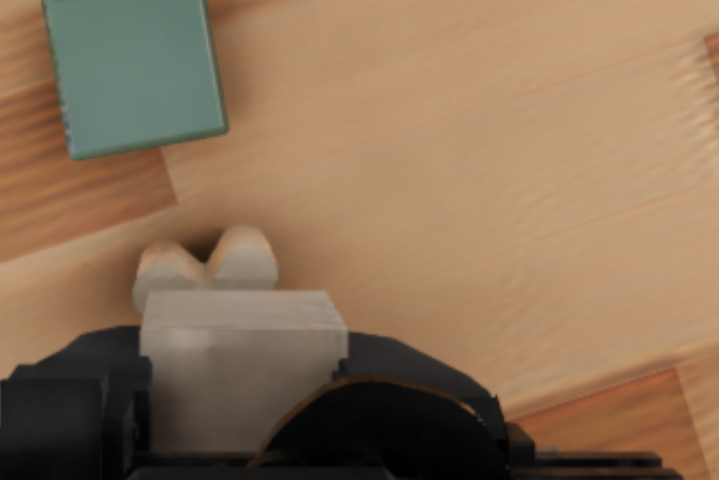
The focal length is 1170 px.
### What's the left-right, up-down, front-back correction to get the jaws on the green block seen at (x=124, y=74), in cm? No need to be exact. Answer in a sentence.
It needs 2 centimeters to the left, 5 centimeters up and 2 centimeters forward.

